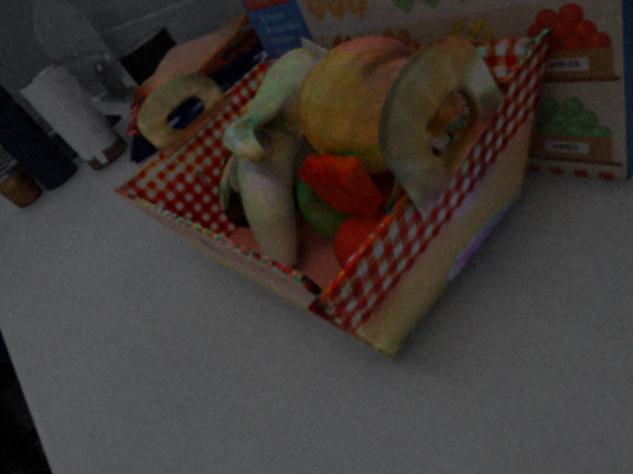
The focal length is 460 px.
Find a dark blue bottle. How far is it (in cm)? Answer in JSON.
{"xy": [28, 151], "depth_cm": 79.1}
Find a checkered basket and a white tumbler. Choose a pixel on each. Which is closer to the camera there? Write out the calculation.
Checkered basket: at (451, 224), depth ≈ 23.7 cm
White tumbler: at (60, 109), depth ≈ 71.2 cm
Depths: 23.7 < 71.2
Closer: checkered basket
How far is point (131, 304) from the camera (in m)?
0.438
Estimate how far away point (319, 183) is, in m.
0.264
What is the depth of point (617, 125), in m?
0.247
